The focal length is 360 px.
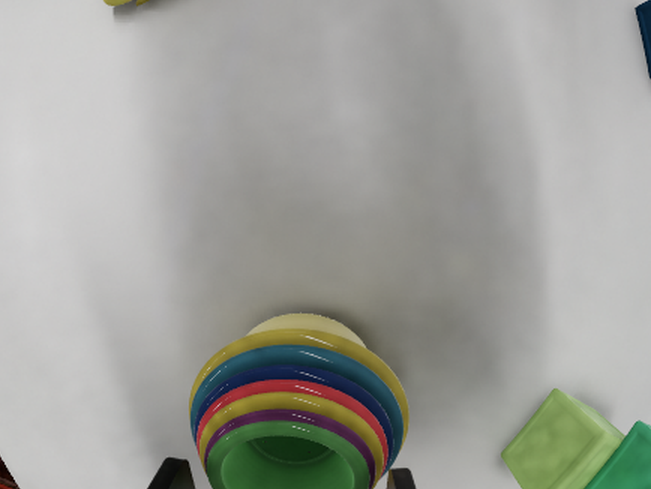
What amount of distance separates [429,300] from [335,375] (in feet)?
0.239

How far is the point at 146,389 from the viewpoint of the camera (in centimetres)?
17.3

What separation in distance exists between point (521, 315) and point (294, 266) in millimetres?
120

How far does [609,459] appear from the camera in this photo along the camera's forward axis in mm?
124

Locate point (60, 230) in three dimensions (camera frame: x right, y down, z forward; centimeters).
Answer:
(-14.4, -0.6, 16.0)

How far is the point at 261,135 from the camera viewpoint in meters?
0.155

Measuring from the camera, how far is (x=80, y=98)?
0.150 m

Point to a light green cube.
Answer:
(587, 440)

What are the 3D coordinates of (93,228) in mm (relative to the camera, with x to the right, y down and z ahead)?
(-120, -7, 160)

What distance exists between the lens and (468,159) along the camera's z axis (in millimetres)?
157

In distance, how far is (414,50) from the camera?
0.489 feet

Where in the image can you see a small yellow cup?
(318, 405)

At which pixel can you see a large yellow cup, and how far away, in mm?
[312,333], 121 mm

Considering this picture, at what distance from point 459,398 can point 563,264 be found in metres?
0.091

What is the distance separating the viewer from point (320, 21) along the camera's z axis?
14.7cm

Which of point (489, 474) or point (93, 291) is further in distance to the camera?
point (489, 474)

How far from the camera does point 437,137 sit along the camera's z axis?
0.510ft

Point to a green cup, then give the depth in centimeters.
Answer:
[285, 471], 13.3 centimeters

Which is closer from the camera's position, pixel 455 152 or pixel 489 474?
pixel 455 152

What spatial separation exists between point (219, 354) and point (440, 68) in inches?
6.14
